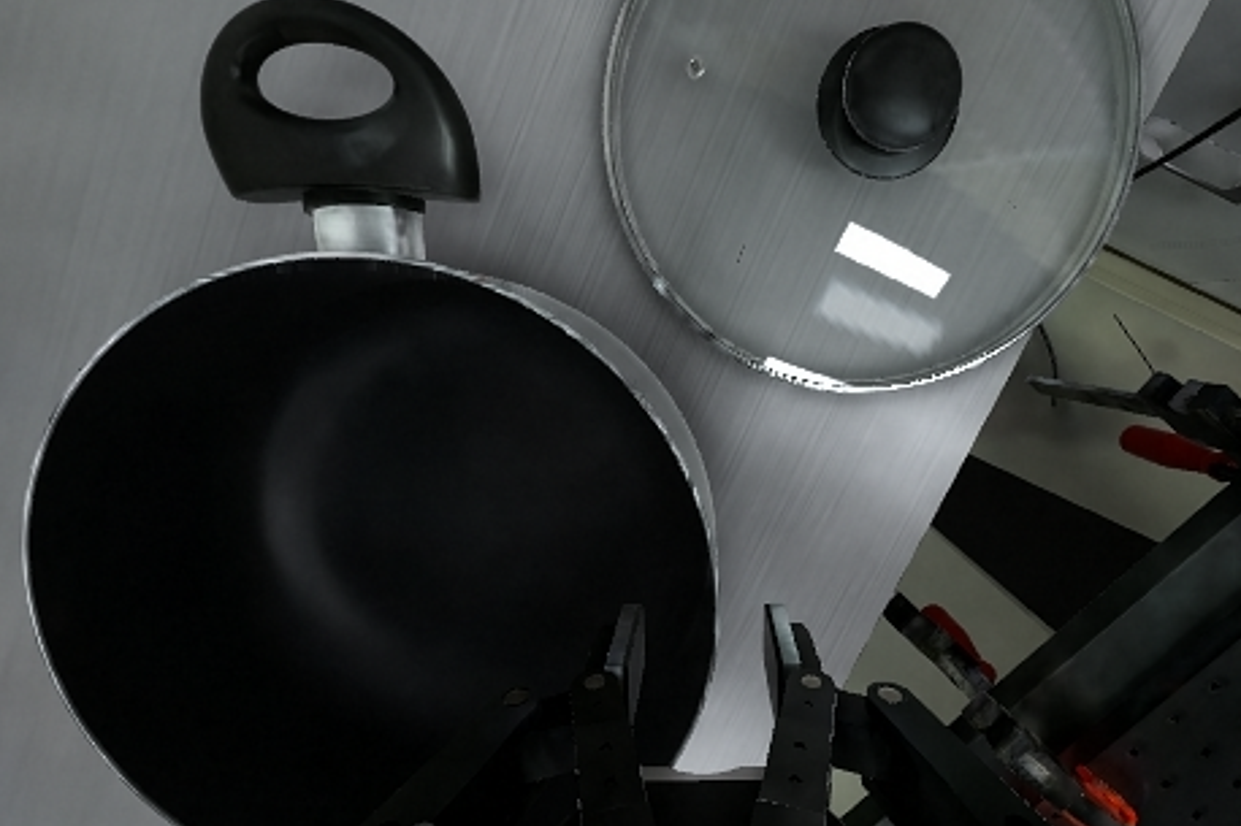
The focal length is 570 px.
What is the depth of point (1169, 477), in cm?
124.1
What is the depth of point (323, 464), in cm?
29.5
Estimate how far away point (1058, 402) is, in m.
1.214
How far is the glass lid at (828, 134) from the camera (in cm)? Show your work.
Real size ≈ 24.2 cm
Opposite edges: (604, 134), (1142, 134)
Size in the image = 1142 − 604 = 538 px
Depth = focal length × real size ÷ size in the image = 570 × 24.2 ÷ 538 = 25.6 cm
